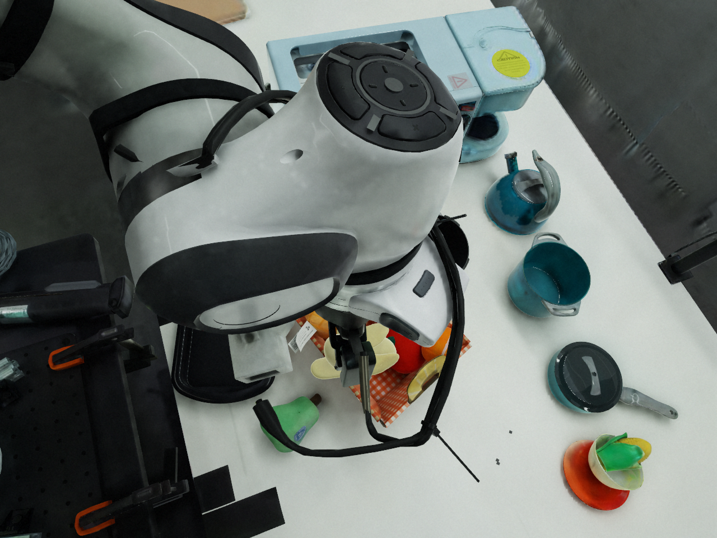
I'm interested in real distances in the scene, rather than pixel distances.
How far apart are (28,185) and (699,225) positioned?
86.66 inches

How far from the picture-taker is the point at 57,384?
23.92 inches

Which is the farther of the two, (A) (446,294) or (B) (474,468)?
(B) (474,468)

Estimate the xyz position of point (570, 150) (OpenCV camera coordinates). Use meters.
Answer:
(0.447, -0.250, 0.965)

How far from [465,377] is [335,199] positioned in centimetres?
61.4

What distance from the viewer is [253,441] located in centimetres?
68.6

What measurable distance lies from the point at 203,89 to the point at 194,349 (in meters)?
0.58

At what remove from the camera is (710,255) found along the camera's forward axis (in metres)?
0.79

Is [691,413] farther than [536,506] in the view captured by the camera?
Yes

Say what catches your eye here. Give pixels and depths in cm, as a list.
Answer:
- teal cooking pot [554, 285]: 83.1 cm
- teal kettle [517, 216]: 83.2 cm
- teal frying pan [638, 398]: 73.7 cm
- cookware [579, 384]: 72.7 cm

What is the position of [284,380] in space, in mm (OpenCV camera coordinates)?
(-117, 176, 726)

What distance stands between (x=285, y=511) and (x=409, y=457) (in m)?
0.20

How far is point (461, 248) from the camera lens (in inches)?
30.67

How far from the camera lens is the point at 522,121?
986 millimetres

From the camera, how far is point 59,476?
1.854ft

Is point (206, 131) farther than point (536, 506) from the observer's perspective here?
No

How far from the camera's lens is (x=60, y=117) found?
180.5 centimetres

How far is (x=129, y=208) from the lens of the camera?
0.706ft
